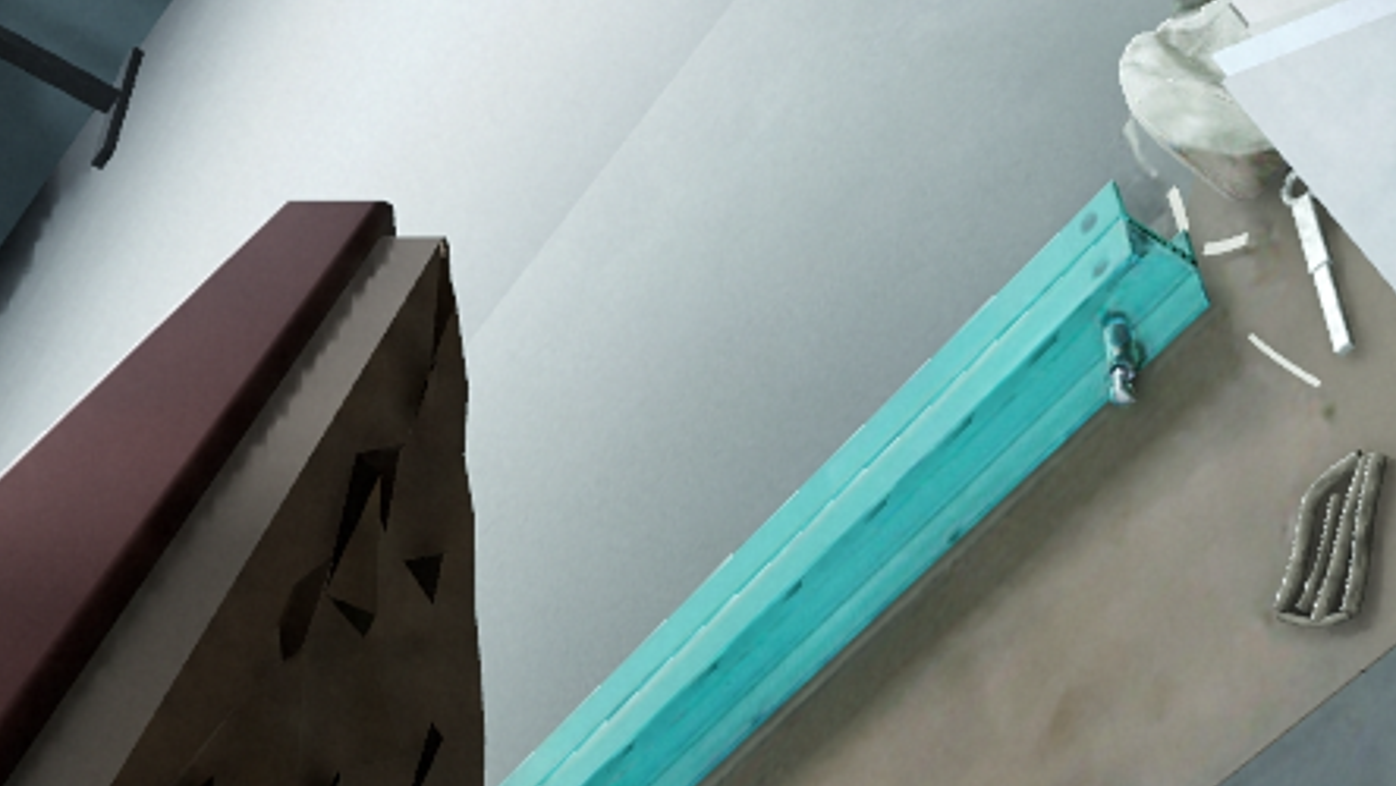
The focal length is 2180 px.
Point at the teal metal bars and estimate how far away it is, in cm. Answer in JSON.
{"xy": [973, 476], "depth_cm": 161.2}
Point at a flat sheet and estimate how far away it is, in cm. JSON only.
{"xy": [1372, 4], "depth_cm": 45.2}
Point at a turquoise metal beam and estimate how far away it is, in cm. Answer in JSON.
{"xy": [775, 539], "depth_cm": 165.9}
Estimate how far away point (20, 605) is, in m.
0.045
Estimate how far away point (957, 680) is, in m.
1.510
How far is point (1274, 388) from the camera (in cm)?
139.8
